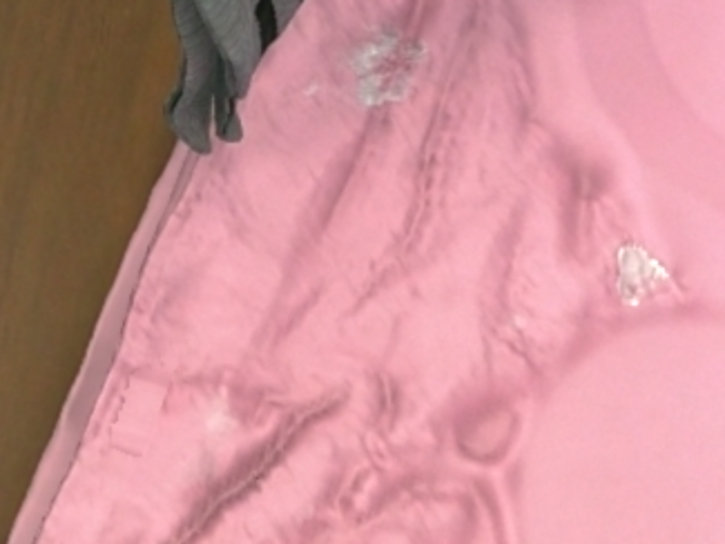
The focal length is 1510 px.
[request] How far away does the point at (563, 36) sit from the point where this was shot? (in centimeters) Tell me briefly.
[reply] Estimated at 41.5 centimeters.
[request] For this image, determine the depth of the point at (315, 357). (in centimeters) Tell me briefly.
[reply] The point at (315, 357) sits about 38.7 centimeters away.
[request] the depth at the point at (592, 61)? (in centimeters) Tell me briefly.
[reply] The depth is 41.3 centimeters.
[request] How far does the camera sit from the point at (632, 447)? (in centimeters) Tell me briefly.
[reply] I'd estimate 39.0 centimeters.
[request] How far does the camera sit from the point at (152, 212)? (in centimeters) Tell me briefly.
[reply] Estimated at 39.6 centimeters.
[request] i need the depth for the point at (237, 498)
(in centimeters) Tell me briefly.
[reply] The depth is 37.5 centimeters.
